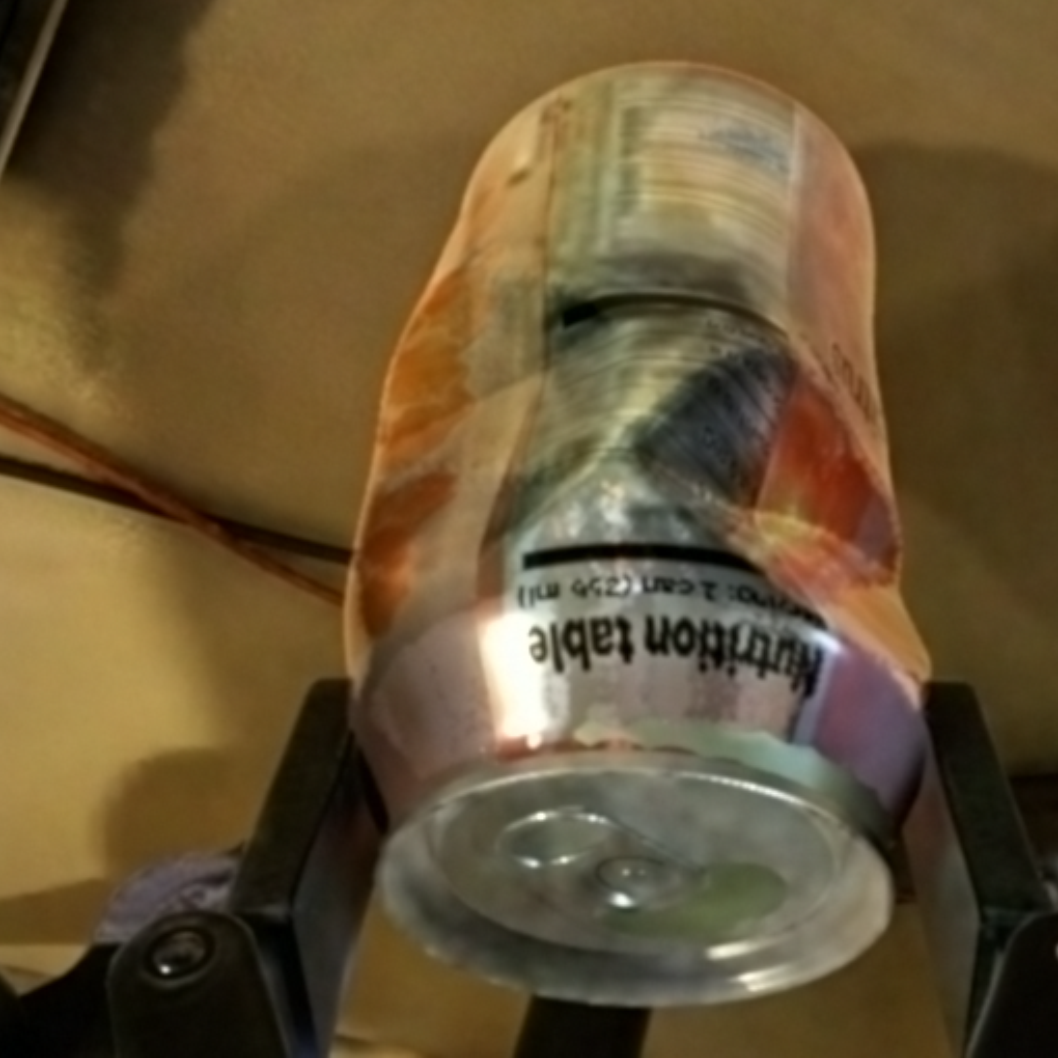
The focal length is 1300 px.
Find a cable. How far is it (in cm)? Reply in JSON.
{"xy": [48, 478], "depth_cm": 31.2}
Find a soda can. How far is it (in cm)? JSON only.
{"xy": [573, 818], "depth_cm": 12.6}
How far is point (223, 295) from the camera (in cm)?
27.8
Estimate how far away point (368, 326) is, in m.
0.28
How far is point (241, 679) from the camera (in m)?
0.38
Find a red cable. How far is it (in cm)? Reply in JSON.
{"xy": [335, 598], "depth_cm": 33.9}
